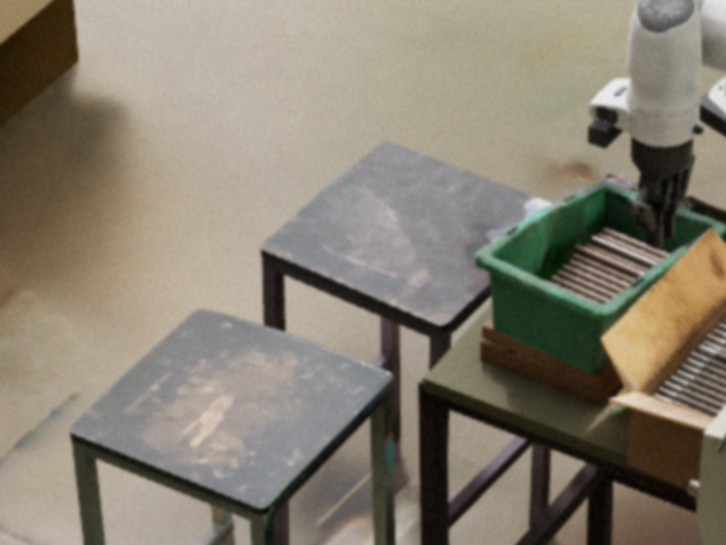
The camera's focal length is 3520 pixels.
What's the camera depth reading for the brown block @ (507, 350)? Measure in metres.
4.43 m.
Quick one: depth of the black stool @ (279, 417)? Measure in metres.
4.56 m.
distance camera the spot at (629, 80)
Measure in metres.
4.27 m.
